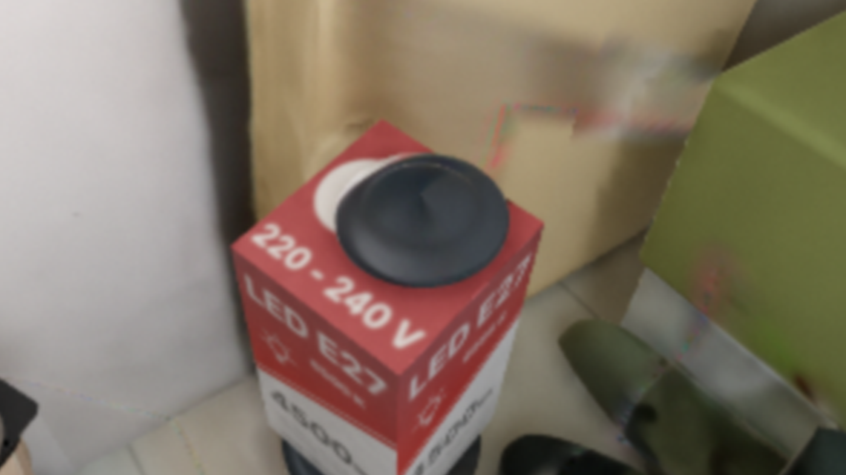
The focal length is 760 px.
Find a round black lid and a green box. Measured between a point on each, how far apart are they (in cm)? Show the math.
Round black lid: pixel (453, 200), depth ~ 45.0 cm
Green box: pixel (815, 214), depth ~ 60.3 cm
Gap in the image plane ~ 31.3 cm
Depth gap = 60.3 - 45.0 = 15.3 cm
Distance = sqrt(gap in the image plane**2 + depth gap**2) = sqrt(31.3**2 + 15.3**2) = 34.8 cm
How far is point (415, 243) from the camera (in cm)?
43.8
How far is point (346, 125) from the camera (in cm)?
57.6
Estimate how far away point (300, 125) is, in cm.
57.6
